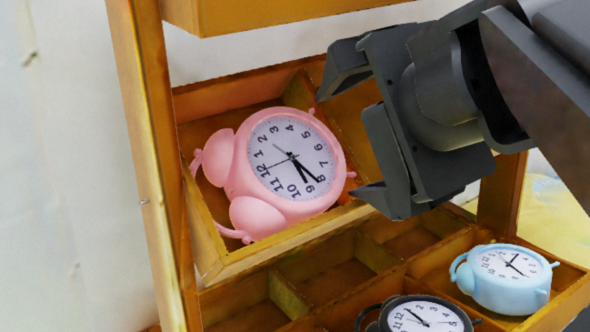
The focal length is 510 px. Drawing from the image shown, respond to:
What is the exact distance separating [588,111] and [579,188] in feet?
0.12

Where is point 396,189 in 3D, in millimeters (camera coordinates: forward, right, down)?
(309, 61, 14)

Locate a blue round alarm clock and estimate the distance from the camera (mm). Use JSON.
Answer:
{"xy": [504, 288], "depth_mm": 543}

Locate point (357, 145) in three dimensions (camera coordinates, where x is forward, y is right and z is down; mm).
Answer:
(469, 57, -18)

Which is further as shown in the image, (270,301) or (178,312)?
(270,301)

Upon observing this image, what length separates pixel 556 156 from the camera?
160 millimetres

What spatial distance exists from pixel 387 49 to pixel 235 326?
14.69 inches

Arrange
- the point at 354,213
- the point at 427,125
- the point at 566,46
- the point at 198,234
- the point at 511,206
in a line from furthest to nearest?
the point at 511,206 → the point at 354,213 → the point at 198,234 → the point at 427,125 → the point at 566,46

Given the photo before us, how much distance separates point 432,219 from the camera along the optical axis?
717mm

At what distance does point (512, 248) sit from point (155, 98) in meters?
0.47

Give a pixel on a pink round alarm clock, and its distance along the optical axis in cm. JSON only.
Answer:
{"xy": [275, 176], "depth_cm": 37.3}

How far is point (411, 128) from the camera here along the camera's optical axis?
293 millimetres

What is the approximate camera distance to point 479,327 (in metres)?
0.53

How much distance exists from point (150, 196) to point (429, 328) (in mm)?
296

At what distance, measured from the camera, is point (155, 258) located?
37.5 centimetres

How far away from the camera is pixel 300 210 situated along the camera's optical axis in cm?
36.4

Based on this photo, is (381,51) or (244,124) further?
(244,124)

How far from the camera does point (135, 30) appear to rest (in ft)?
0.92

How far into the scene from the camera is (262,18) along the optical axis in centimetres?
27.6
